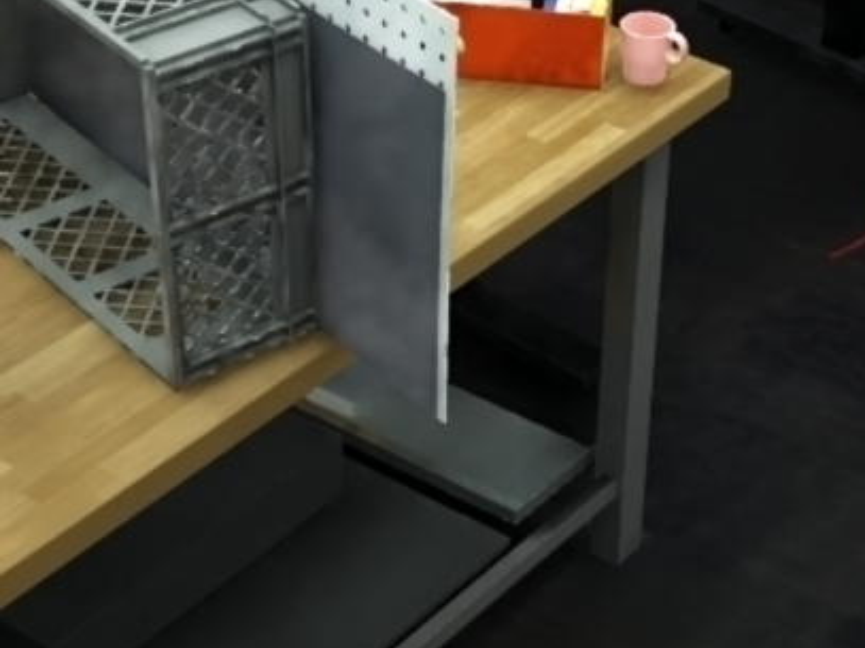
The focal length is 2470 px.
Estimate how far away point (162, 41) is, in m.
2.10
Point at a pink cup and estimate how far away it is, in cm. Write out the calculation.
Pixel: (636, 30)
Endpoints: (654, 13), (654, 84)
Size in the image = 84 - 13 = 71 px
Physical size ≈ 8.2 cm
Distance from the camera = focal length · physical size / size in the image = 2470 · 8.2 / 71 = 285.3 cm
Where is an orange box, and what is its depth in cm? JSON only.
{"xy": [549, 37], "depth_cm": 273.0}
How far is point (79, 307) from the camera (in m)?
2.33
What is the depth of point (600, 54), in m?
2.74
